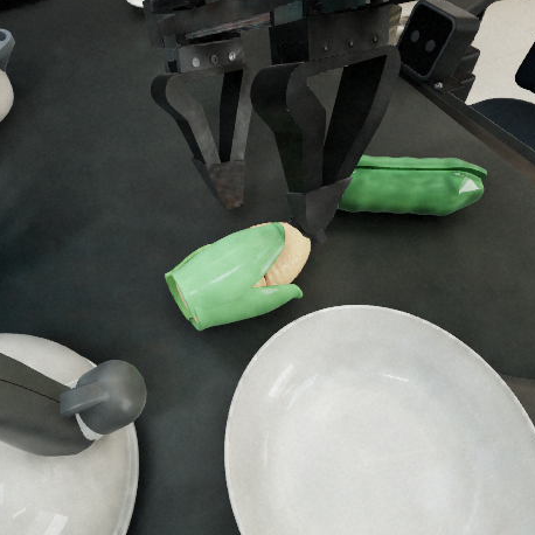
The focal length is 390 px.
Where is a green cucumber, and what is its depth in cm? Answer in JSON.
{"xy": [405, 178], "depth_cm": 22.1}
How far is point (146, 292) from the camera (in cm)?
23.0
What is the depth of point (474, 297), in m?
0.208
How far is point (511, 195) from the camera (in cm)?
24.6
